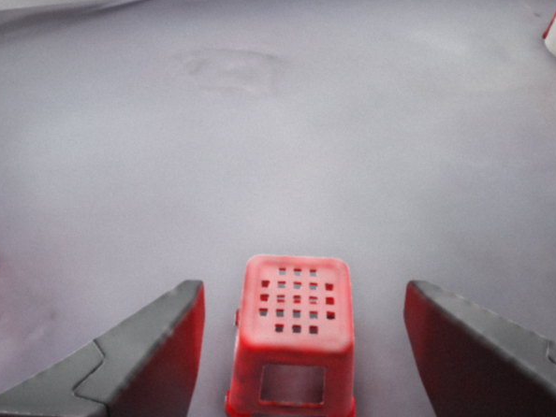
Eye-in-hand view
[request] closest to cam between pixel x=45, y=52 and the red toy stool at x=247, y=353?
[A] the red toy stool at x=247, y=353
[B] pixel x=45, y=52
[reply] [A]
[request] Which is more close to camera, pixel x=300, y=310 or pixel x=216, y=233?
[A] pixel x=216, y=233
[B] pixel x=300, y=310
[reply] [B]
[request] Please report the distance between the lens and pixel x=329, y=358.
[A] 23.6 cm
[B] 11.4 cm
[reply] [B]
